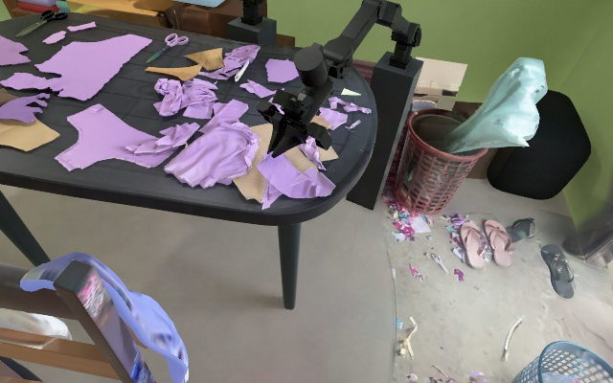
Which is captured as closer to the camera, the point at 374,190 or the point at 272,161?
the point at 272,161

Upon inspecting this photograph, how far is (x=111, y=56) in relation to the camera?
1.12 metres

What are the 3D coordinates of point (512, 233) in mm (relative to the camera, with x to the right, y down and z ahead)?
(964, 195, 1646)

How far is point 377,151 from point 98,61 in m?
1.02

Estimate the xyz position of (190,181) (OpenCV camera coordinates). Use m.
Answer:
(-0.251, -0.022, 0.760)

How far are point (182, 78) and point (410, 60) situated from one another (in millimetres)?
765

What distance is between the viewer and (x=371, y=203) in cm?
163.9

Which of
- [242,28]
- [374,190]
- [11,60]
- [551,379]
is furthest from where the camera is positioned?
[374,190]

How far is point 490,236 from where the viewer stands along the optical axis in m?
1.58

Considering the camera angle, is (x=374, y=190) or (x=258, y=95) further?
(x=374, y=190)

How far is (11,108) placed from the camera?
0.88 m

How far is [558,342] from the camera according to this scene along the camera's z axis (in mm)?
1076

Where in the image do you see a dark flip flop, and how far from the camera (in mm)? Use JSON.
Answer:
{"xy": [514, 230], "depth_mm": 1658}

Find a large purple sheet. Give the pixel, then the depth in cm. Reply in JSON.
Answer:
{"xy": [71, 63], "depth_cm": 107.0}

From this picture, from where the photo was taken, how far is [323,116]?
3.220 feet

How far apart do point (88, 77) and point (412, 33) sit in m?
0.98

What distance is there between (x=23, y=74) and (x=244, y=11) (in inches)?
29.55

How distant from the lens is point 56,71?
1.03 m

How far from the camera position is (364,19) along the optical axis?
0.80 m
